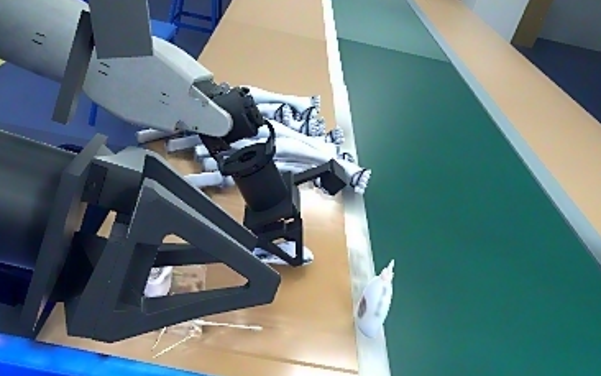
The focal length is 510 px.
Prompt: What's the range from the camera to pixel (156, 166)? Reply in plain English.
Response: Somewhere near 275 mm.

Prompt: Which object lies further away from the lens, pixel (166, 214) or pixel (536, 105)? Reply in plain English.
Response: Pixel (536, 105) sits farther back.

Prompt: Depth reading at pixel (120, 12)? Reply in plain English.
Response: Somewhere near 205 mm.

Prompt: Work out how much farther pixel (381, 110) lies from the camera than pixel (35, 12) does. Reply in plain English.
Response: Pixel (381, 110) is farther by 771 mm.

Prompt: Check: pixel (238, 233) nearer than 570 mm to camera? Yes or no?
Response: yes

